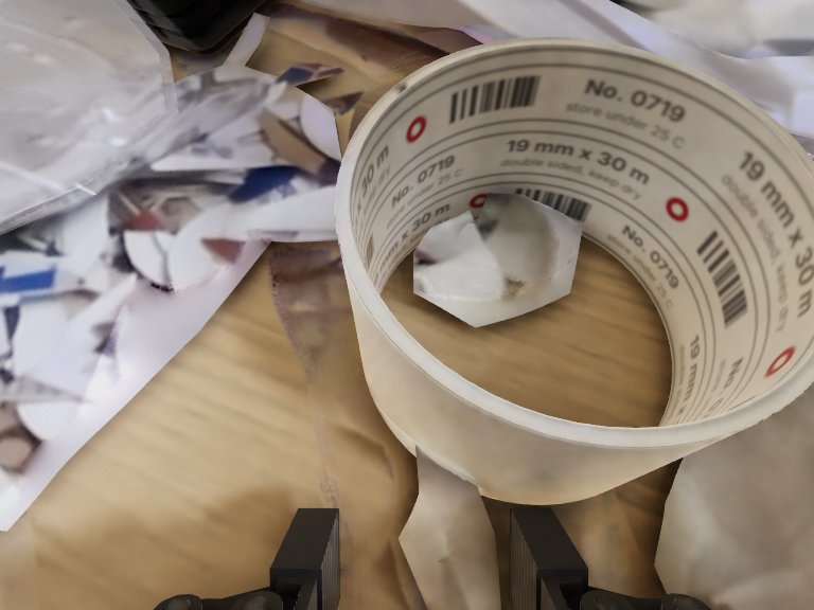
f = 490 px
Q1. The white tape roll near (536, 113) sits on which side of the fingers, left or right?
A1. Right.

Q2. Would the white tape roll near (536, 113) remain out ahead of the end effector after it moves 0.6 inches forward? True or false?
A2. true

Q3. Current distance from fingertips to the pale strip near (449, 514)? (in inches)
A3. Something like 0.4 inches.

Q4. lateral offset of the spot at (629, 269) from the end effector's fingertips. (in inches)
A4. Approximately 2.4 inches to the right.

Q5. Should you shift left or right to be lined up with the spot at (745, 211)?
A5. The answer is right.

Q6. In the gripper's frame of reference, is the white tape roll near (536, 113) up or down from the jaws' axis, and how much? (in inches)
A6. The gripper's vertical error to the white tape roll near (536, 113), expressed in its own frame, is 3.6 inches up.

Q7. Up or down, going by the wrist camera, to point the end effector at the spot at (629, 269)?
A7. Shift up, then it points at the spot at (629, 269).

